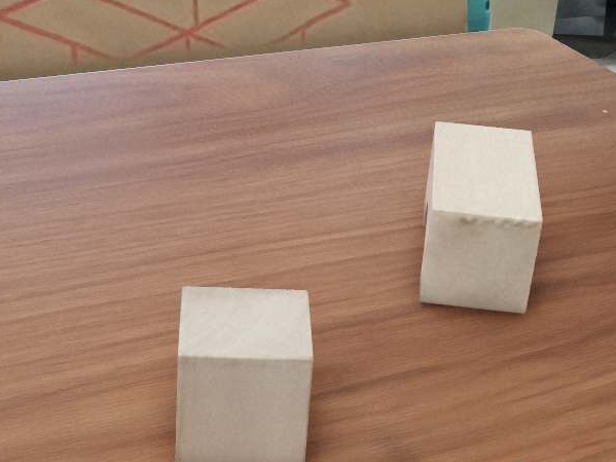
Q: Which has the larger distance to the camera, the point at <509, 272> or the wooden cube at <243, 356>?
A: point at <509, 272>
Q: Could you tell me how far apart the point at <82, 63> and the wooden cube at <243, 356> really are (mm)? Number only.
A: 264
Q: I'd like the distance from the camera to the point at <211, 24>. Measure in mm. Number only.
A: 515
